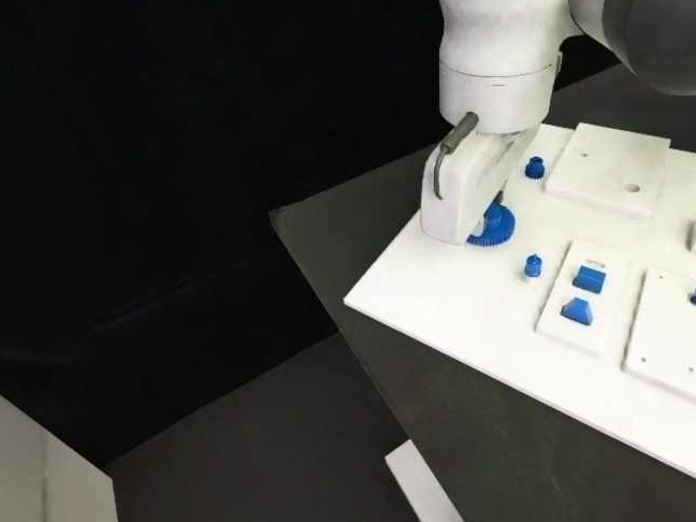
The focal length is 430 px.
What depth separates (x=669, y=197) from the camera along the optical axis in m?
0.43

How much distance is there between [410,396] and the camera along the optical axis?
0.34 meters

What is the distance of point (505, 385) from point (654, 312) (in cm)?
13.7

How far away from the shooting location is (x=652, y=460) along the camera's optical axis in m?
0.29

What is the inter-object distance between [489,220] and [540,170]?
129mm

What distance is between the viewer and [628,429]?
294 millimetres

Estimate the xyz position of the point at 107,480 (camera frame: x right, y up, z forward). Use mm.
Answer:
(-529, -474, 1111)

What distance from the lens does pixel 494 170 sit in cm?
33.7

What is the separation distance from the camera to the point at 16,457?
816 mm

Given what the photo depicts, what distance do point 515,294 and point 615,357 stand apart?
89 millimetres

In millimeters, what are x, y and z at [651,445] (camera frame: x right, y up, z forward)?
(202, -116, 286)

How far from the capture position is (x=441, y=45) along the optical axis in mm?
299

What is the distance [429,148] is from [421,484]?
0.74 m

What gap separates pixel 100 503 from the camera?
40.54 inches

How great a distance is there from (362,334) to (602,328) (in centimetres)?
19.5

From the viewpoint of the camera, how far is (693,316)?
328 millimetres

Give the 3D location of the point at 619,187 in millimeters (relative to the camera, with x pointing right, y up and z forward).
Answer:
(295, 84, 431)
